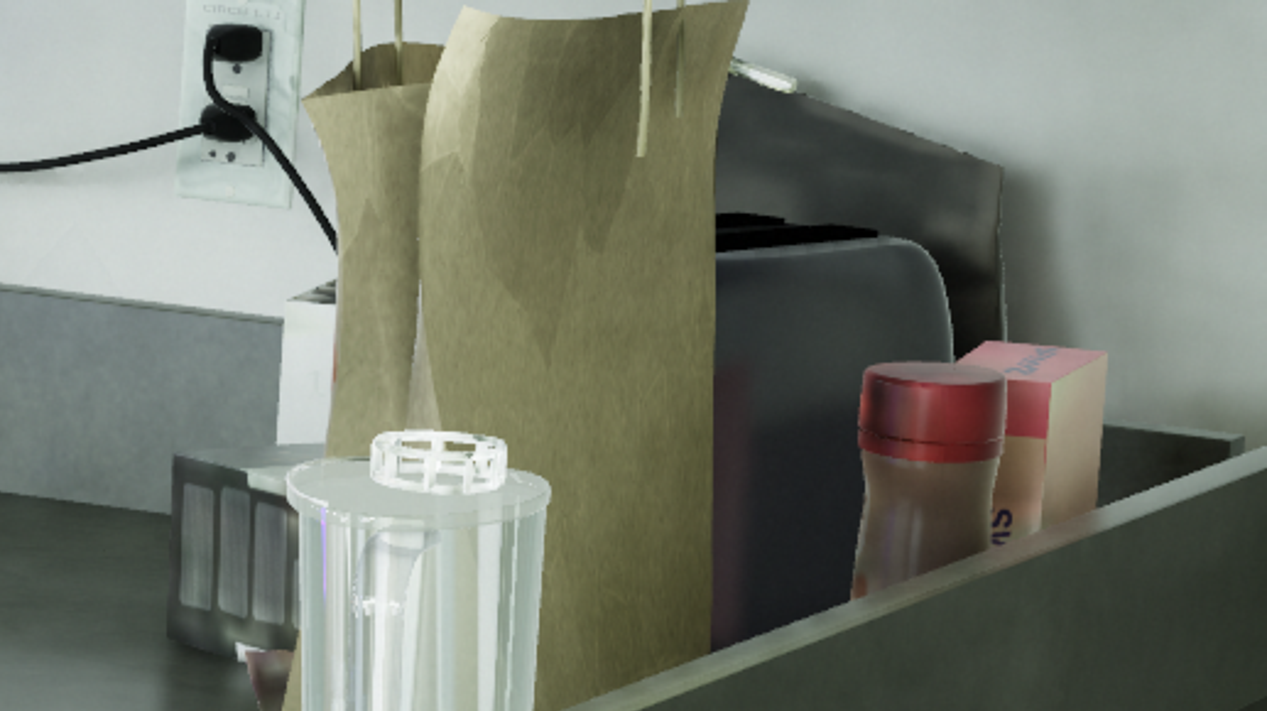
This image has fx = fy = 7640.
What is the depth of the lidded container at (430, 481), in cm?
295.0
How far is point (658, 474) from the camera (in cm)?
312.2
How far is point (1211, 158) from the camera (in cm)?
358.4
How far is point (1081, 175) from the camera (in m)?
3.612
